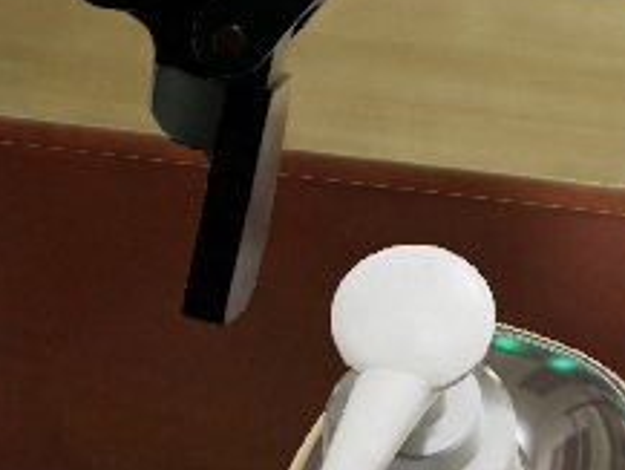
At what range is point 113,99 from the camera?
1.32m

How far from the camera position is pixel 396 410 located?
79.4 centimetres

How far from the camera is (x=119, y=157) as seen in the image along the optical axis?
112.6 centimetres

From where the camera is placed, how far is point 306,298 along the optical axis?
3.636 feet

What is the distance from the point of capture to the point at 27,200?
3.680 ft

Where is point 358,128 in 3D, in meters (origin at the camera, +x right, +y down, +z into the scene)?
(0.011, -0.025, 1.310)

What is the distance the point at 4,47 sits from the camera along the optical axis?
4.347 feet

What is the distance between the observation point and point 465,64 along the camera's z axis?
51.87 inches

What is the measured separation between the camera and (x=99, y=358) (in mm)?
1104

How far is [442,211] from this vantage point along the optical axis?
1.12 metres

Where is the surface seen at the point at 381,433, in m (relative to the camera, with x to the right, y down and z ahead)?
(0.010, 0.029, 0.793)
